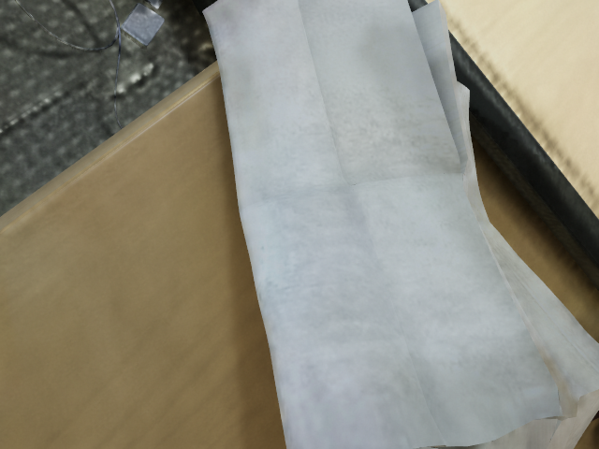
From the viewpoint of this photo, pixel (423, 395) is 141 millimeters away.
Relative to the camera, pixel (10, 400) sits at a depth of 182 millimeters.
Looking through the camera, pixel (453, 400) is about 144 millimeters away.
Between pixel (424, 403) and pixel (23, 428), the one more in the foreground is pixel (424, 403).
Looking through the camera, pixel (228, 143) is about 214 millimeters away.
The distance from pixel (23, 428) to pixel (423, 395) is 126 millimeters.
